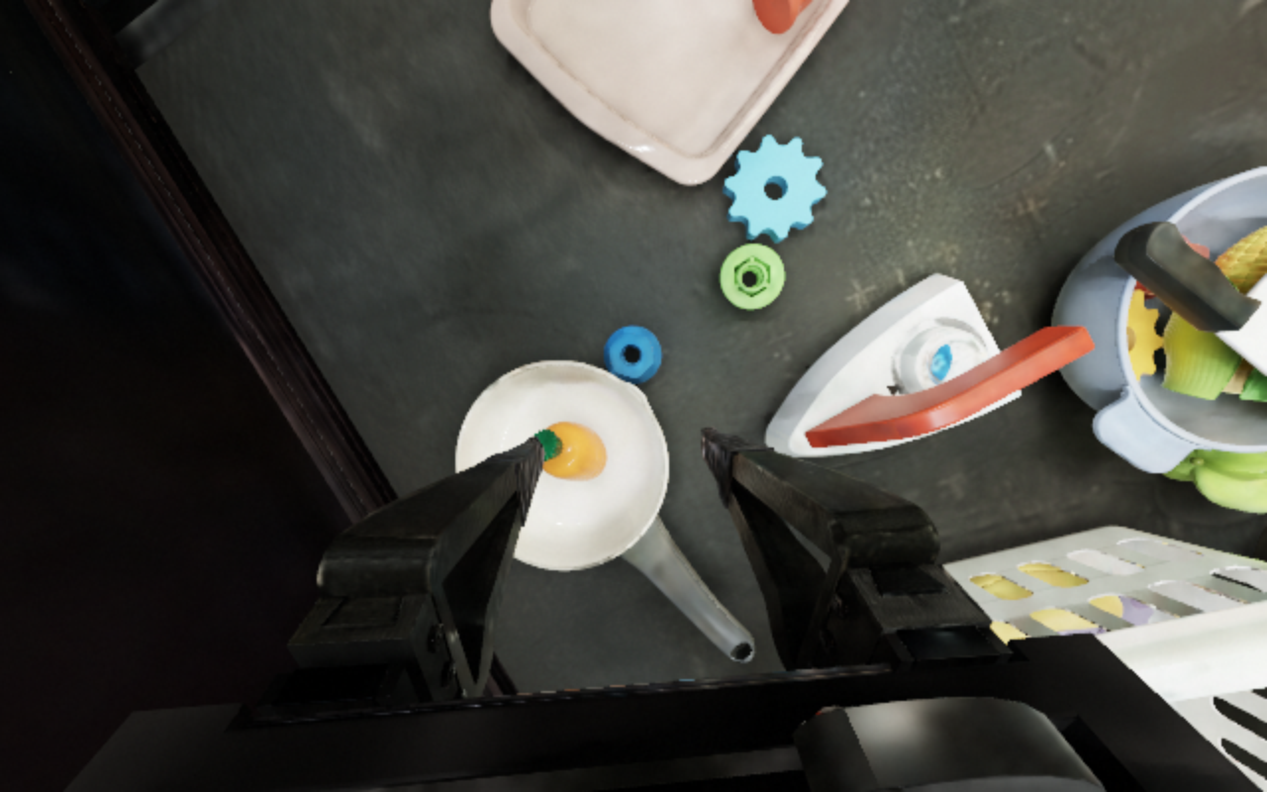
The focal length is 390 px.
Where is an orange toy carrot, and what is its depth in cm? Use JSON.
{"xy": [565, 454], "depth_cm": 21.2}
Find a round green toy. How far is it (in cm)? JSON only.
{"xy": [765, 290], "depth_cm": 21.4}
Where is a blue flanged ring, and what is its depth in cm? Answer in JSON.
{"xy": [646, 343], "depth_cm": 22.1}
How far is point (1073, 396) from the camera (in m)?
0.223
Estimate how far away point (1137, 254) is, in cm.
15.6
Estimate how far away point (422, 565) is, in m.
0.071
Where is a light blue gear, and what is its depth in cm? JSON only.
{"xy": [802, 177], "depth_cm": 21.0}
